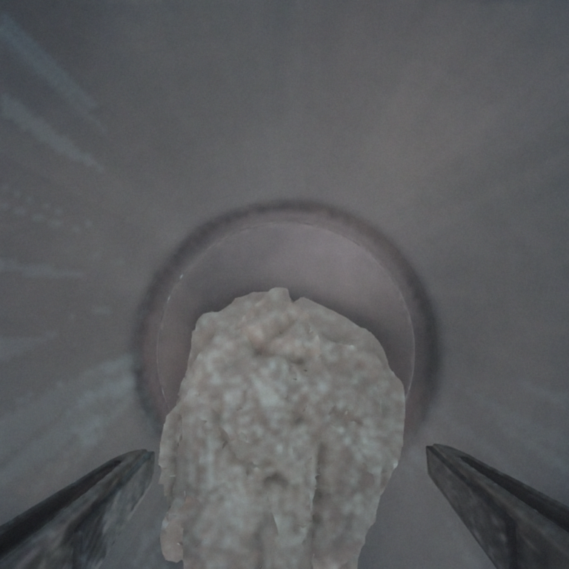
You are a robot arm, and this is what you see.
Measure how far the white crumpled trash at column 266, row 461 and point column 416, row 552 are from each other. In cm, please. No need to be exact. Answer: The distance is about 9 cm.
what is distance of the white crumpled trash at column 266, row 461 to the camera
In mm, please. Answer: Somewhere near 75 mm.
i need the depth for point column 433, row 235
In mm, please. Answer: The camera is 127 mm from point column 433, row 235.
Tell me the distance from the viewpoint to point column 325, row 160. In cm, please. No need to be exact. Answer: I'd estimate 12 cm.
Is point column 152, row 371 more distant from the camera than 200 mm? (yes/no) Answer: no
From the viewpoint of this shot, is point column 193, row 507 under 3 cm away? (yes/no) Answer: no
